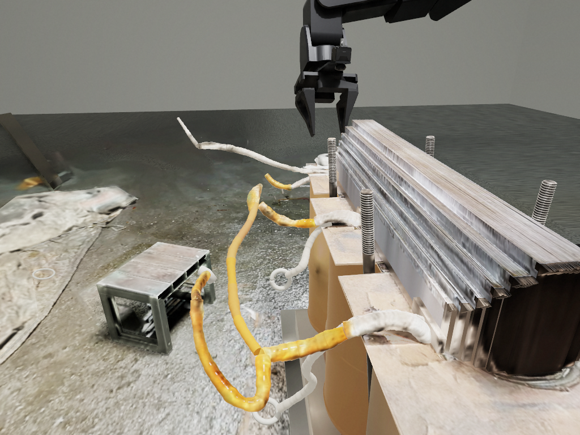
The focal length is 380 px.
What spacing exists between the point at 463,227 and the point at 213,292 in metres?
0.95

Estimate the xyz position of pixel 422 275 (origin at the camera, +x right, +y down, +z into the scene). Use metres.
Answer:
(0.103, 0.045, 0.297)

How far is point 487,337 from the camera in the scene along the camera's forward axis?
24.3 centimetres

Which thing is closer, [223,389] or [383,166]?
[223,389]

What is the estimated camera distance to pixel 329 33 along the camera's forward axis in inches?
26.31

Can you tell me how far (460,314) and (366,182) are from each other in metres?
0.24

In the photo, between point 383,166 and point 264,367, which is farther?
point 383,166

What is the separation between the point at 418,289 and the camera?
30.6 centimetres

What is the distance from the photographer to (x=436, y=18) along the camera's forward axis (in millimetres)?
765

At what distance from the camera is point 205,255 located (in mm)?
1092

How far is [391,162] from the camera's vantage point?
1.453 ft

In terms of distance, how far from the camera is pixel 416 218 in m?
0.34

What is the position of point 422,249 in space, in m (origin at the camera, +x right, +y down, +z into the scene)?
(0.108, 0.026, 0.312)

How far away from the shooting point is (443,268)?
0.28m

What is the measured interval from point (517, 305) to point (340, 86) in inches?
20.16

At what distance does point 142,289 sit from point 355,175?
63.1 cm

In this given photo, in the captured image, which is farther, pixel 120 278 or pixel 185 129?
pixel 120 278
